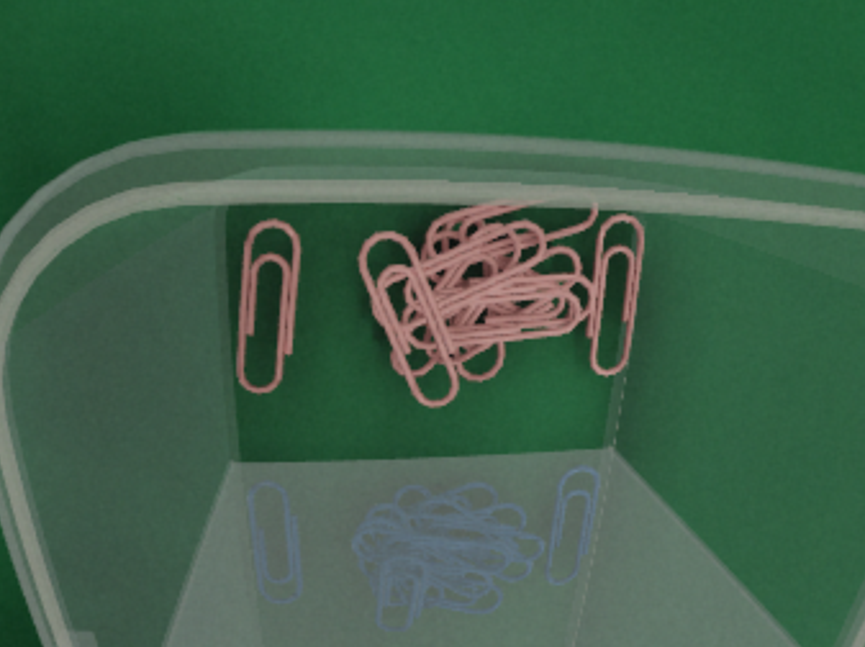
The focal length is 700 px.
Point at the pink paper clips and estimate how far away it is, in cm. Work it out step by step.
Location: (488, 293)
Edge pixels: (385, 326), (579, 271)
Span in pixels = √((579 − 385)² + (326 − 271)²) = 202 px
Actual span ≈ 3.2 cm
Distance from the camera = focal length × actual span / span in pixels = 700 × 3.2 / 202 = 11.1 cm
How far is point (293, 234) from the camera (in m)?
0.100
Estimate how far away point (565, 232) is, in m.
0.106
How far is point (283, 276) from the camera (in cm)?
10.3
